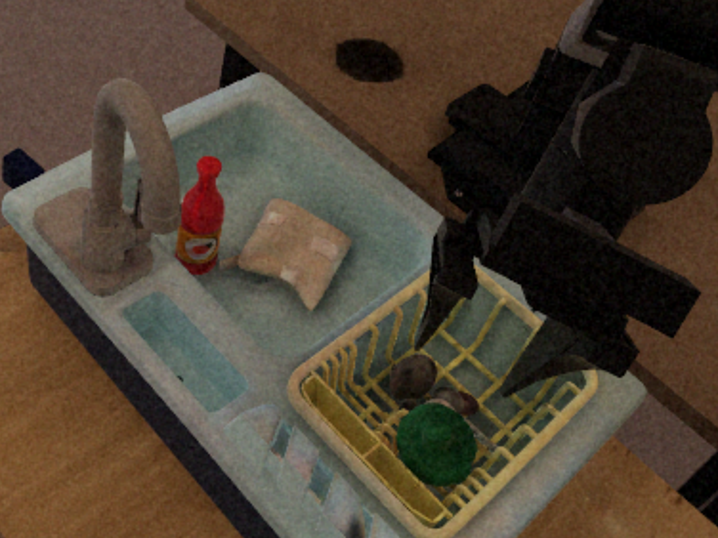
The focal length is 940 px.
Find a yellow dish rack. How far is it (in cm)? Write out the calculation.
Position in the image: (329, 414)
Edges: (367, 316), (520, 469)
Size in pixels = √((520 − 367)² + (469 − 316)²) = 216 px
Physical size ≈ 13.1 cm
Depth = focal length × physical size / size in pixels = 940 × 13.1 / 216 = 57.0 cm
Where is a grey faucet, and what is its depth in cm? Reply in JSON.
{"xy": [60, 237], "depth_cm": 64.2}
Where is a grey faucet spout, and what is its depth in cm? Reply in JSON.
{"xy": [102, 231], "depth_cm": 59.7}
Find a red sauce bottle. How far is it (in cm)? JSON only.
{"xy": [203, 224], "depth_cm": 67.5}
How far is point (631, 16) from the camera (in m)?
0.492
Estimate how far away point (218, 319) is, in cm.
62.2
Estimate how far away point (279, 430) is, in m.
0.570
